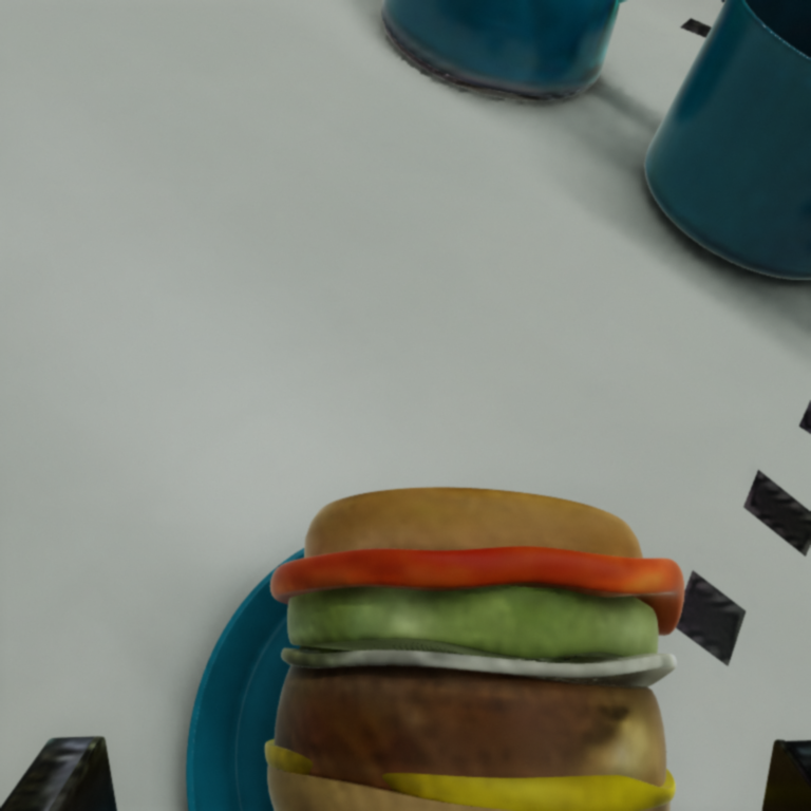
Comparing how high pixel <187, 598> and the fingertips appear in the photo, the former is higher.
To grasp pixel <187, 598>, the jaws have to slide left.
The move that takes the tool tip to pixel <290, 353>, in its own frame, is 0.041 m left, 0.033 m up and 0.123 m forward.
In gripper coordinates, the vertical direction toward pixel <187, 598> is down.
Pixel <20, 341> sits 0.164 m from the gripper's fingertips.
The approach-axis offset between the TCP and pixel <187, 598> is 0.059 m.
